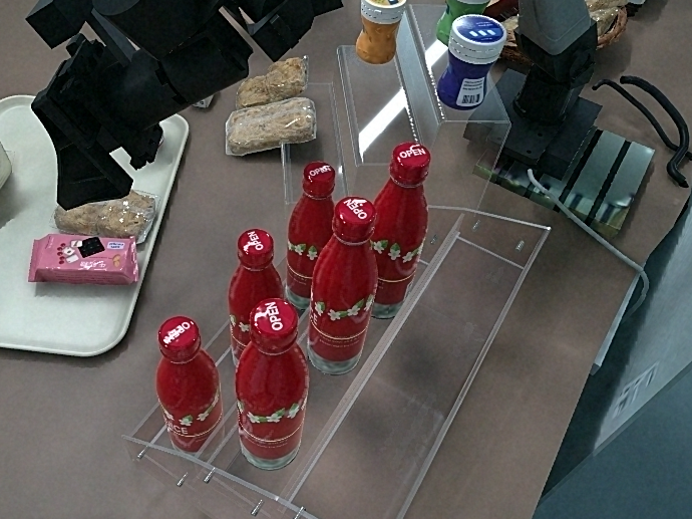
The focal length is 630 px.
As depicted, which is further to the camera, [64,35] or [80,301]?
[80,301]

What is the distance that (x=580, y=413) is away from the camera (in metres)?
0.863

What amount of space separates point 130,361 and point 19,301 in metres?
0.143

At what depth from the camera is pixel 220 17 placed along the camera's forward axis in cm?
45.1

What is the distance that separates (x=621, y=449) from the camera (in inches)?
56.50

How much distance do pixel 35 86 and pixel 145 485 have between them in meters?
0.602

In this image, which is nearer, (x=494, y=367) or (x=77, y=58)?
(x=77, y=58)

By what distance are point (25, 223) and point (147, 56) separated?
1.124 ft

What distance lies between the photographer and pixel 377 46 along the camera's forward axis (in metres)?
0.794

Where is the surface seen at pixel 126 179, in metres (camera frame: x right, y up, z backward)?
(-0.184, 0.067, -0.514)

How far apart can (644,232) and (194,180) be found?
0.569 m

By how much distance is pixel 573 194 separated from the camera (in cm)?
81.1

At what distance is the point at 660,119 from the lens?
95.5 centimetres

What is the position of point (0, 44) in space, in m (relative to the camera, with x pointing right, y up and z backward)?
(-0.520, 0.323, -0.911)

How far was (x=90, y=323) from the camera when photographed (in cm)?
63.8

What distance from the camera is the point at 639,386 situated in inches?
25.55

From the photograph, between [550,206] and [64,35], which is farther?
[550,206]
